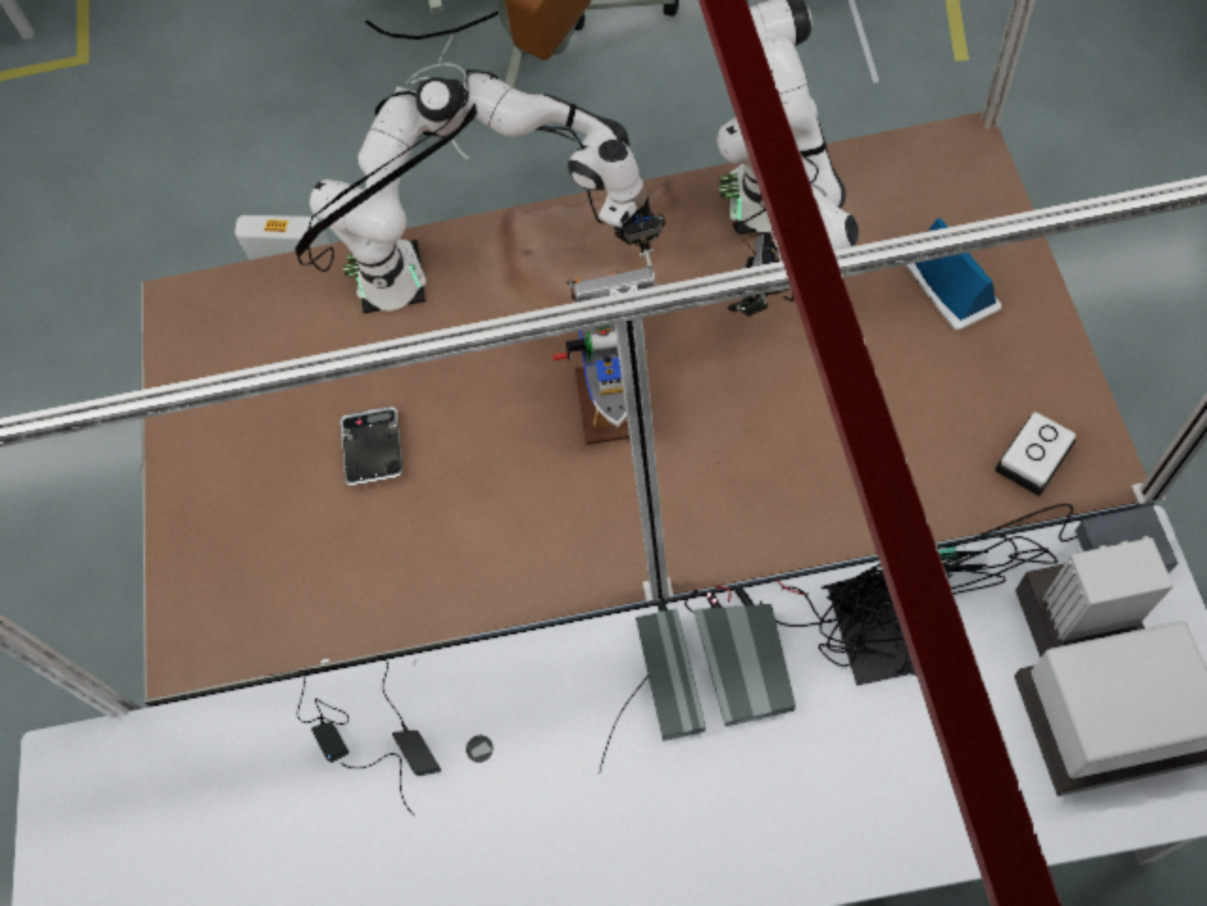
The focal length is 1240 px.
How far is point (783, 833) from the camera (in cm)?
262.3
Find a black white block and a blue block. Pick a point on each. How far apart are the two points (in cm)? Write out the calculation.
Black white block: at (1030, 452), depth ≈ 290.5 cm
Blue block: at (960, 293), depth ≈ 310.4 cm
Gap across the image ≈ 41.1 cm
Depth gap = 310.4 - 290.5 = 19.9 cm
Distance = √(gap across the image² + depth gap²) = √(41.1² + 19.9²) = 45.7 cm
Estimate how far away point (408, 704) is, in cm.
281.7
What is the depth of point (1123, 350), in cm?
389.4
